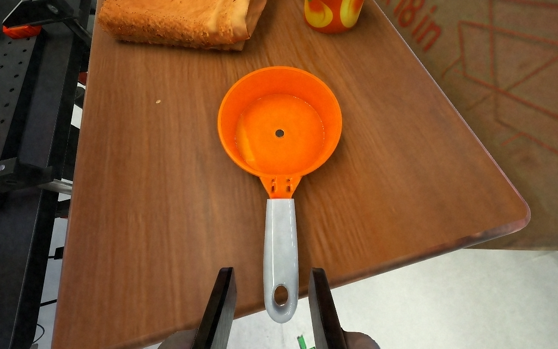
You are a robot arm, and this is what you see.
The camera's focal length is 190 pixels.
The scene depth at the orange toy pan at (285, 118) is 16.1 cm.
The scene depth at the clamp at (34, 11) is 26.0 cm.
The scene depth at pixel (278, 239) is 10.4 cm.
The scene depth at pixel (253, 157) is 15.3 cm.
The scene depth at pixel (447, 190) is 14.4 cm.
The scene depth at pixel (406, 199) is 14.2 cm.
Of pixel (372, 57) and pixel (226, 209), the more remote from the camera is pixel (372, 57).
The camera is separated from pixel (495, 18) by 16.0 cm.
